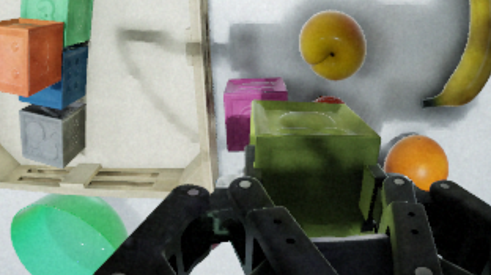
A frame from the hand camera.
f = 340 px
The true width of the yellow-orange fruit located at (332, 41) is 60 mm.
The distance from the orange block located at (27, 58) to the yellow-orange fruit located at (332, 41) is 237 mm.
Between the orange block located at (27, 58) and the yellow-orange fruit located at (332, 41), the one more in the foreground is the orange block.
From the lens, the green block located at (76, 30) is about 288 mm away.
